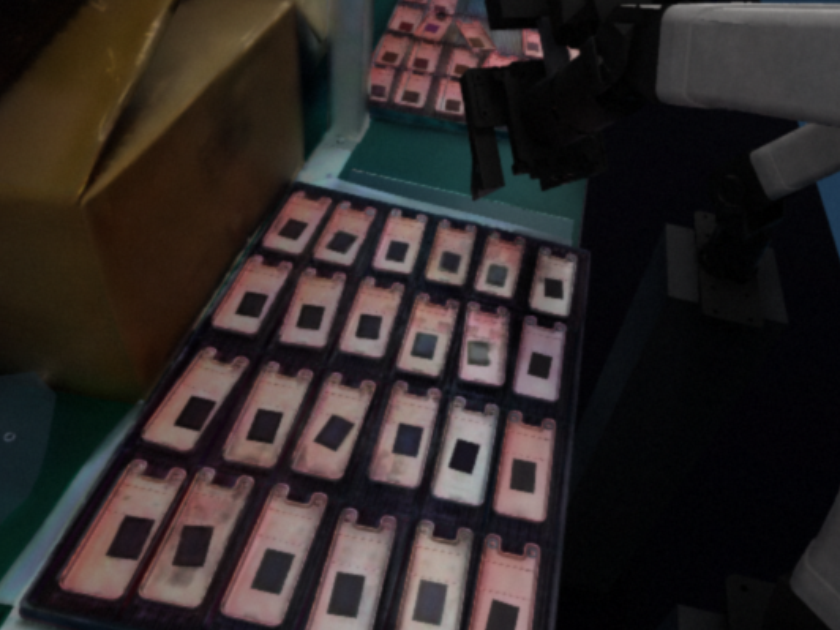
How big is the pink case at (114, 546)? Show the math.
Real size ≈ 9.2 cm
Edge pixels: (85, 596), (156, 478)
Size in pixels = √((156 - 85)² + (596 - 478)²) = 138 px
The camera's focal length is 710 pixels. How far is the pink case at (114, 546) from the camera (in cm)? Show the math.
Depth = focal length × real size / size in pixels = 710 × 9.2 / 138 = 47.3 cm
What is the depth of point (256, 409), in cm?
59.2
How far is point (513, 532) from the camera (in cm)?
55.5
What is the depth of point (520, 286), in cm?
75.9
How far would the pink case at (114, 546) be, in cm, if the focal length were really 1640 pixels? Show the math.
Depth = focal length × real size / size in pixels = 1640 × 9.2 / 138 = 109.3 cm
